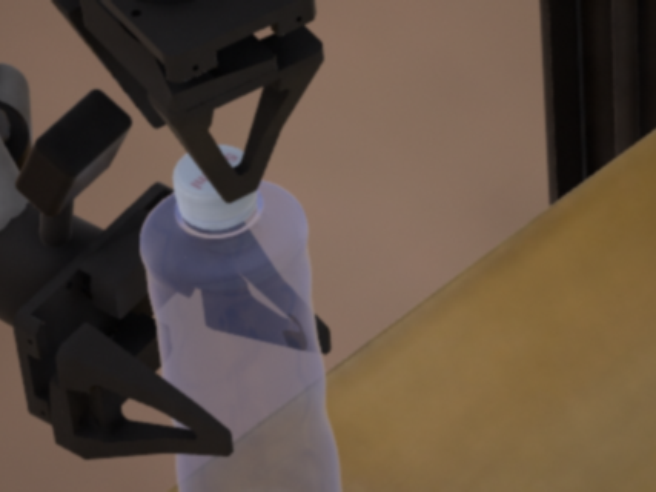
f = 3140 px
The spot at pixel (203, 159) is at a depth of one hundred twenty centimetres.
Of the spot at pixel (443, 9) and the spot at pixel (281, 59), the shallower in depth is the spot at pixel (281, 59).
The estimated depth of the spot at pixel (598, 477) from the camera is one hundred forty-four centimetres.
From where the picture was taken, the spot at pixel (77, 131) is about one hundred thirty centimetres away.
